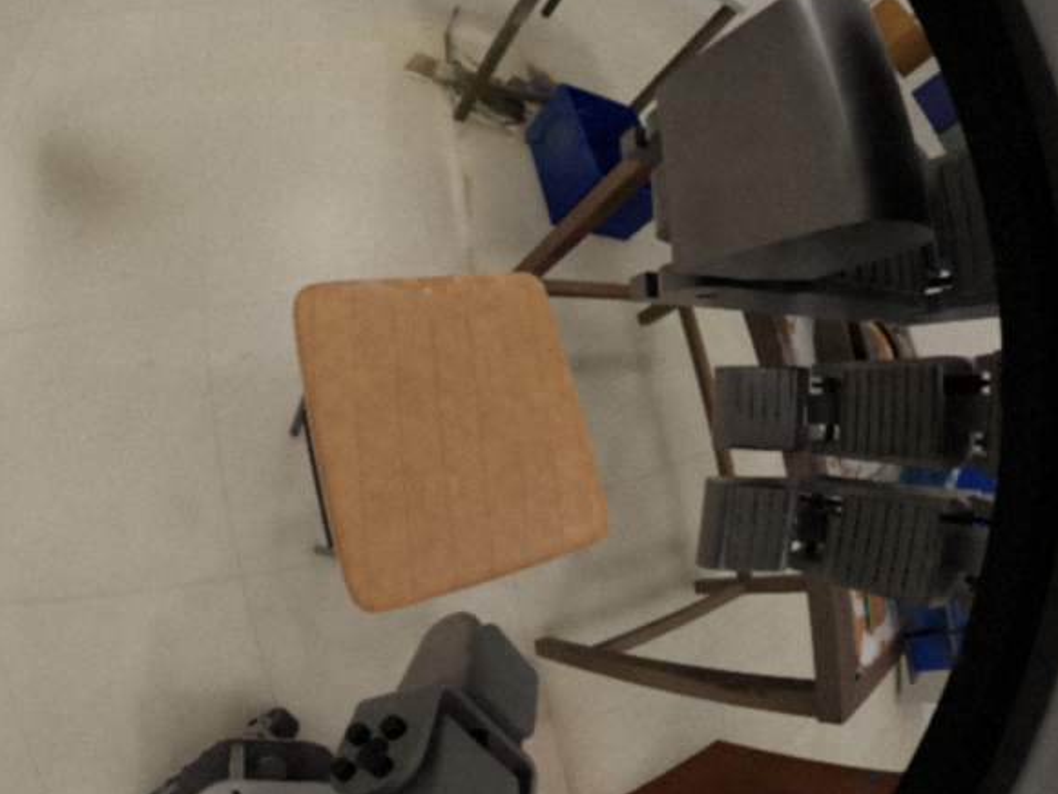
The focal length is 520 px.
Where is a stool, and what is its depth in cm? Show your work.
Pixel: (502, 468)
Edges: (397, 277), (474, 585)
Span in the image = √((474 - 397)² + (585 - 277)²) = 317 px
Actual span ≈ 34.9 cm
Distance from the camera = focal length × actual span / span in the image = 520 × 34.9 / 317 = 57.2 cm
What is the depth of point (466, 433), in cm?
55.4
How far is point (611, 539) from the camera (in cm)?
130.1
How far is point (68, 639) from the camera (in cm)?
74.6
